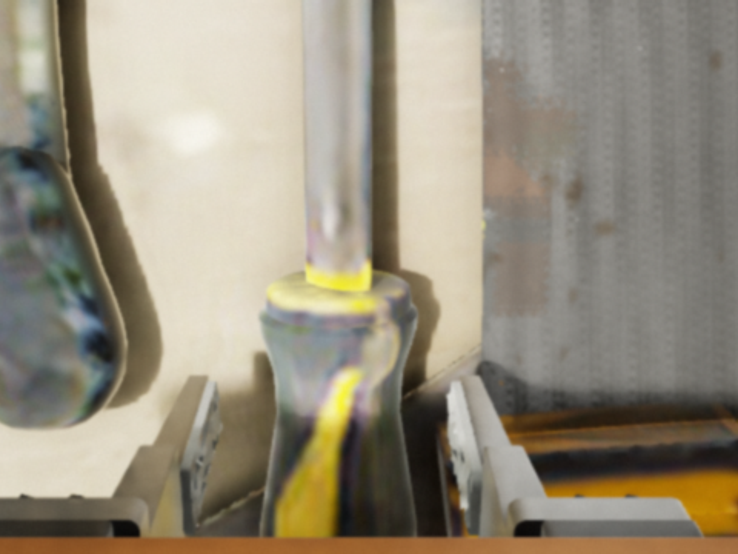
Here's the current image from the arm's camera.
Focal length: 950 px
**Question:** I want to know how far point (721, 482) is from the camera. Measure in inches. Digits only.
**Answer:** 9.3

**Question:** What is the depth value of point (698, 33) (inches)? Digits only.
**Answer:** 8.4

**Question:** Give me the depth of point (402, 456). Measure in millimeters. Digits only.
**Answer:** 230

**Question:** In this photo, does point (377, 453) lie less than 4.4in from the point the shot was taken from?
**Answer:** No

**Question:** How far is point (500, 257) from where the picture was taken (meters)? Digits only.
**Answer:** 0.229

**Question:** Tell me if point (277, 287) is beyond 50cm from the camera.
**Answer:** No

